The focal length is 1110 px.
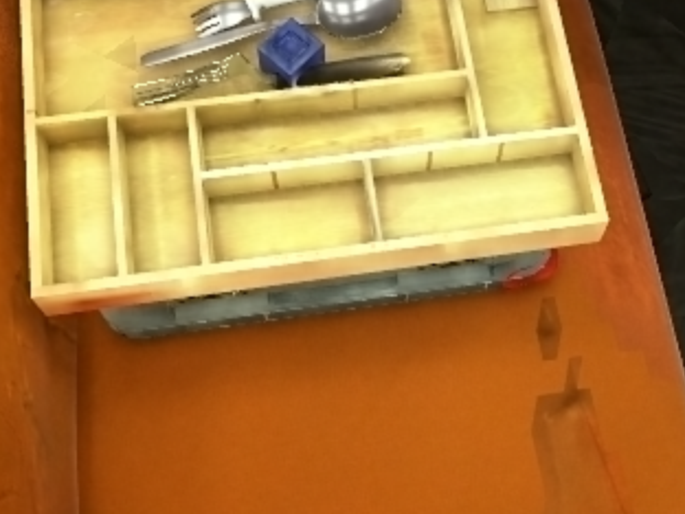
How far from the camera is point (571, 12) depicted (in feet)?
3.824

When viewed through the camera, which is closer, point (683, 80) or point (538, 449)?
point (538, 449)

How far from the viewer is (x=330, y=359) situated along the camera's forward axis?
0.994 m

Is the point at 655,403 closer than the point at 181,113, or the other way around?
the point at 181,113

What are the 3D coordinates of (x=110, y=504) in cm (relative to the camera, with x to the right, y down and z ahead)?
(-19.4, 20.9, 96.2)

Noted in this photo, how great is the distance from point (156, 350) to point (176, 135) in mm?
196

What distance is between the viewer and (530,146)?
906 mm

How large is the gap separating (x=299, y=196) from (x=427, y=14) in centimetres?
20.7

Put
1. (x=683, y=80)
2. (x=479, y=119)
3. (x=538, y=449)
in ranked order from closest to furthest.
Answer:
(x=479, y=119) < (x=538, y=449) < (x=683, y=80)

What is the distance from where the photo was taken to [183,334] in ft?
3.307

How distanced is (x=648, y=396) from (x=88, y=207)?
517 millimetres

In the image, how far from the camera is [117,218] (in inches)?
34.61

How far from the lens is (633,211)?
109.5cm

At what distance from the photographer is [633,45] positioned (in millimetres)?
1638

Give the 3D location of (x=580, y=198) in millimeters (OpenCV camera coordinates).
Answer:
(198, -48, 909)

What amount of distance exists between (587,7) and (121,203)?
58.2 cm

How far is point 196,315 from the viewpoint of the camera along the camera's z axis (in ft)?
3.229

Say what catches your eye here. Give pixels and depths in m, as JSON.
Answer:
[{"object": "large silver steel spoon", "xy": [363, 1], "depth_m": 0.982}]
